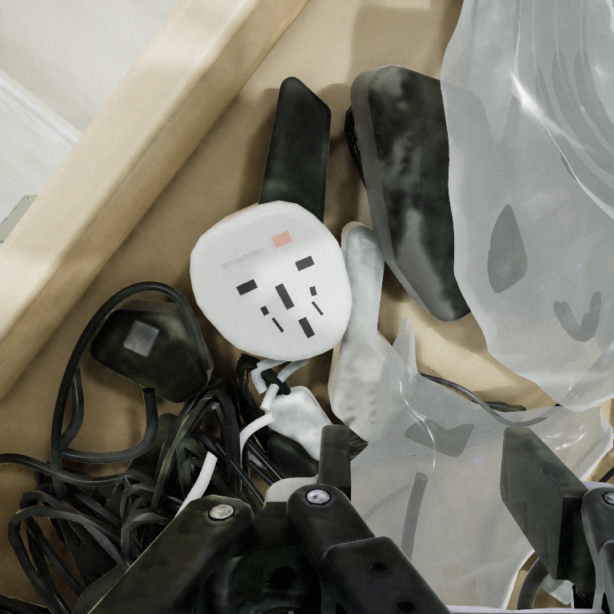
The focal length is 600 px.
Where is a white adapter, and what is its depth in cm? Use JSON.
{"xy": [287, 281], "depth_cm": 21.0}
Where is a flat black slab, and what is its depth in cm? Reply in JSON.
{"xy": [308, 117], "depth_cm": 20.6}
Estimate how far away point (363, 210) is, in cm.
24.6
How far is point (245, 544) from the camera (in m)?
0.11
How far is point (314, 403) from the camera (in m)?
0.24
